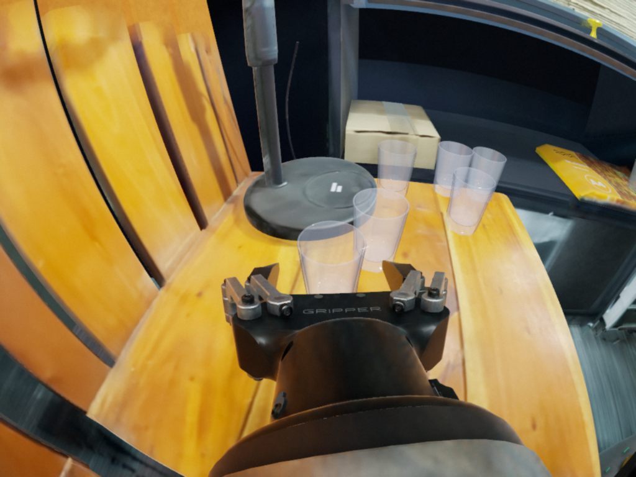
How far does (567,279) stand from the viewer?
1.807ft

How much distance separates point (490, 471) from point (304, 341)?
0.067 m

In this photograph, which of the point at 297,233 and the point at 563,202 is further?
the point at 563,202

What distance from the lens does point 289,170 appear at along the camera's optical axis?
401mm

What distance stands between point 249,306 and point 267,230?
21.9 centimetres

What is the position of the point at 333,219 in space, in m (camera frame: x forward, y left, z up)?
(0.320, -0.016, 0.020)

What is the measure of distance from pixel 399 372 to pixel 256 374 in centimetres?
6.8

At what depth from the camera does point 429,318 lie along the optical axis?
11.1 centimetres

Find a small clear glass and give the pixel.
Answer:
[321, 255]

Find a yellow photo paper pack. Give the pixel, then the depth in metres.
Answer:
[599, 187], 0.401 metres

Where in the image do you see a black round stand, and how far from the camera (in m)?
[301, 200], 0.347 m

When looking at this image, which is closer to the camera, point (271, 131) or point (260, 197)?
point (271, 131)

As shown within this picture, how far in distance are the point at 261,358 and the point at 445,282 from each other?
0.348ft

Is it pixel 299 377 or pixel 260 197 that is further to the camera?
pixel 260 197

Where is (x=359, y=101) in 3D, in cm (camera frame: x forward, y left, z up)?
(58.6, -8.8, 29.2)

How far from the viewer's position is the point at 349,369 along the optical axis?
0.213 feet

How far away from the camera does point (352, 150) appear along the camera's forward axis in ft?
1.561

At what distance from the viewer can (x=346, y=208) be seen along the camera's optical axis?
33.2 cm

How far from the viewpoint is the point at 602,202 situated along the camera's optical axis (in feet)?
1.289

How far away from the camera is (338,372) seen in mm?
65
